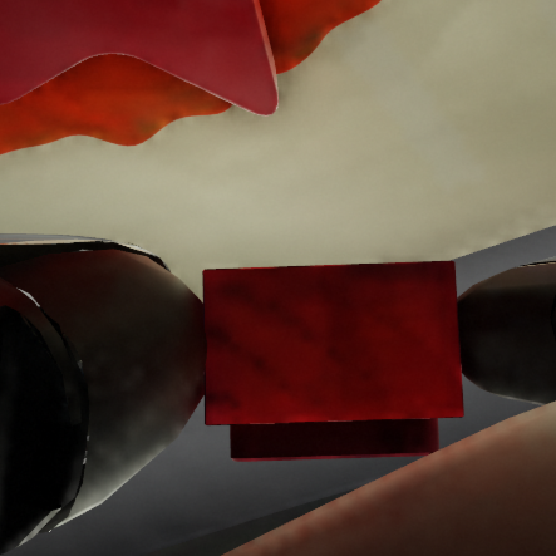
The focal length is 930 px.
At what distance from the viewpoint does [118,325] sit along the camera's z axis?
3.89 inches

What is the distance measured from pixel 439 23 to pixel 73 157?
2.61 inches

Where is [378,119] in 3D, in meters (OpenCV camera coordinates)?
(0.017, -0.027, 0.160)

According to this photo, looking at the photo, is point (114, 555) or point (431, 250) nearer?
point (431, 250)

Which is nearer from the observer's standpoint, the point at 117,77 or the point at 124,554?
the point at 117,77

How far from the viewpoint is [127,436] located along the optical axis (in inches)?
3.93

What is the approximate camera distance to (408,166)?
6.64 inches

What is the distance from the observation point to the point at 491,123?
0.533 feet

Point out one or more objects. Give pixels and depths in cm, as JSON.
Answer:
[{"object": "red toy brick", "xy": [281, 373], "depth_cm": 11.6}]

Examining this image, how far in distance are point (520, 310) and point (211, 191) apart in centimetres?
8.0

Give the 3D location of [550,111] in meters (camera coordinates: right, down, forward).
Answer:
(0.047, -0.029, 0.161)

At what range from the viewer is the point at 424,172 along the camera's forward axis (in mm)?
170

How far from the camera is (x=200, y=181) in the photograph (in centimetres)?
16.9

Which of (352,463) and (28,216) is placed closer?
(28,216)

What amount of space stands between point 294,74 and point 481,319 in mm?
60

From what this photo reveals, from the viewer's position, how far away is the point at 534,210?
0.18 meters

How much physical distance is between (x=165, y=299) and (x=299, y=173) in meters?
0.07

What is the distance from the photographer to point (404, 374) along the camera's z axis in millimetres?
115
